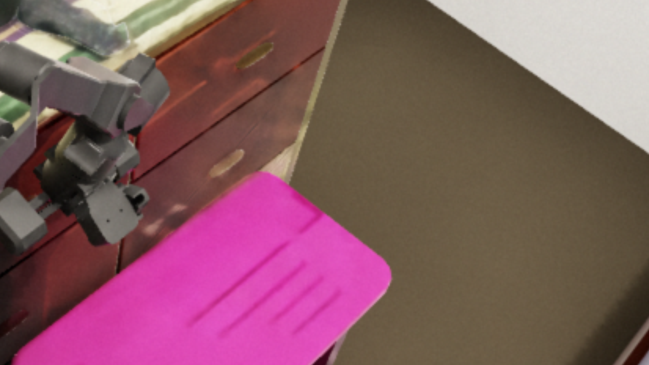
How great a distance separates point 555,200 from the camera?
246.9 centimetres

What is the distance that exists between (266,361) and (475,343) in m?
0.674

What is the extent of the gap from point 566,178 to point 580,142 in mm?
135

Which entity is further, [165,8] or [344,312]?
[344,312]

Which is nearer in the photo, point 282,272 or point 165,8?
point 165,8

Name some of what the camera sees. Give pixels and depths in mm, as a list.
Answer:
- pink plastic stool [140,337]: 1585 mm

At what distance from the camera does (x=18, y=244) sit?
109.3cm

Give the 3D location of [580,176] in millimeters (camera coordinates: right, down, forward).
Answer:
(589, -12, 2537)

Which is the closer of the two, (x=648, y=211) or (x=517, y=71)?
(x=648, y=211)

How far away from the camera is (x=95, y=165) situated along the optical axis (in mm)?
1039

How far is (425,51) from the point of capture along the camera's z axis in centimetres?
269.6

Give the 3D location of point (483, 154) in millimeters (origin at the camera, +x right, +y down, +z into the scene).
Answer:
(361, -62, 2509)

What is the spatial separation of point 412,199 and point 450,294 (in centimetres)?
25.0

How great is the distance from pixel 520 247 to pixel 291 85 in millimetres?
782

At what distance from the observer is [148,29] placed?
51.84 inches

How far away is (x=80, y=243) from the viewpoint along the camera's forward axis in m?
1.528

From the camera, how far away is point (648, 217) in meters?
2.502

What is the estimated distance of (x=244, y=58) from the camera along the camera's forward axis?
157.8 centimetres
